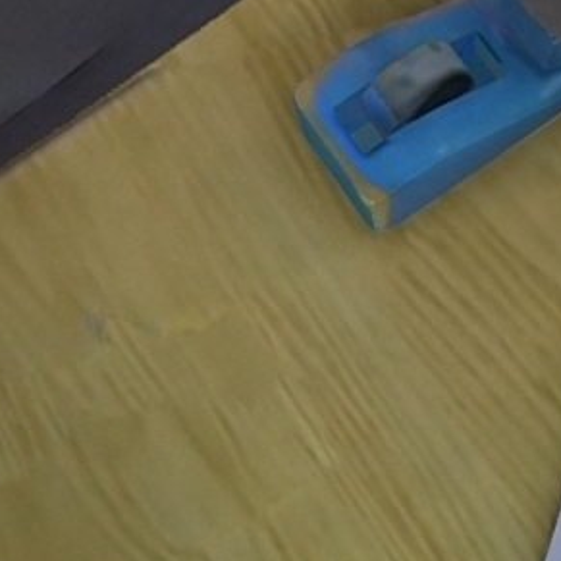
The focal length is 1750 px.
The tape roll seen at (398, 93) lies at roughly 61.1 cm from the camera.
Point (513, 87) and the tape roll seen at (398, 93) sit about 4.7 cm from each other.
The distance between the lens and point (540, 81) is 63.5 cm.
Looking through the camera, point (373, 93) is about 61.8 cm away.
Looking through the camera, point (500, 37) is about 64.0 cm away.
